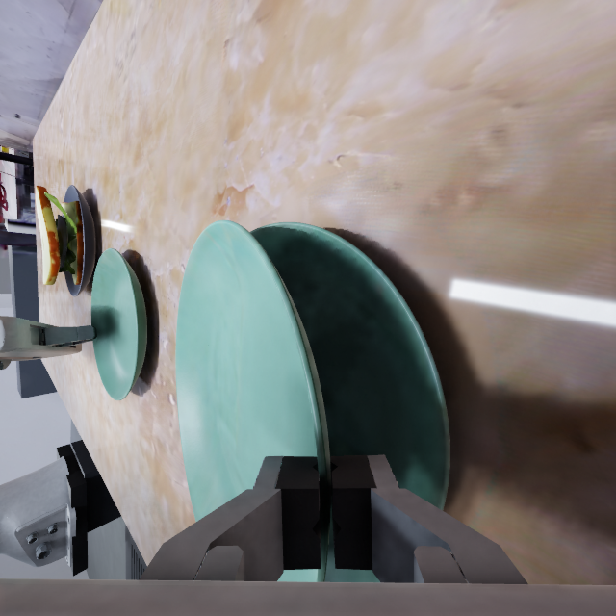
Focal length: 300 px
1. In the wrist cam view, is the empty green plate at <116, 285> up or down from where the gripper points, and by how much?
Up 74 mm
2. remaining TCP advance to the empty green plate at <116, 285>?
~295 mm
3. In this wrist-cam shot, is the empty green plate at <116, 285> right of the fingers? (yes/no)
No
